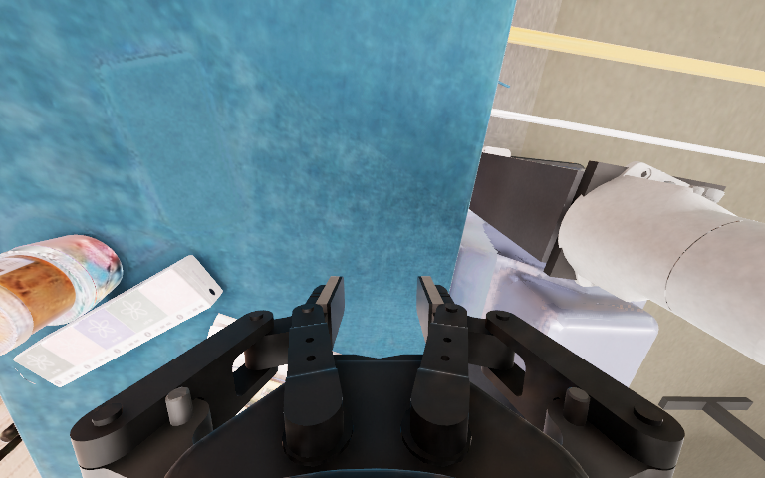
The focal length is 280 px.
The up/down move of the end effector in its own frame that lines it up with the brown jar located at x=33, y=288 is 4.6 cm down.
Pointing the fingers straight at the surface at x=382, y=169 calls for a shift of 0.2 cm right and 6.9 cm up.
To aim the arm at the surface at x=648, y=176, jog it 35.8 cm right and 6.0 cm up.
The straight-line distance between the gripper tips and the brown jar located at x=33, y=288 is 36.9 cm.
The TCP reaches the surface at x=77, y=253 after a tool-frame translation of 35.6 cm left, 2.6 cm down and 17.4 cm forward.
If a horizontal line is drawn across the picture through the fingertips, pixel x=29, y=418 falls below it.
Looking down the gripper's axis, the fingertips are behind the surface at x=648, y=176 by 24.5 cm.
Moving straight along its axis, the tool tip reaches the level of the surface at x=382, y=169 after 23.2 cm.
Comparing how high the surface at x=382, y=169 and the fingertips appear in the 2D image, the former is higher.
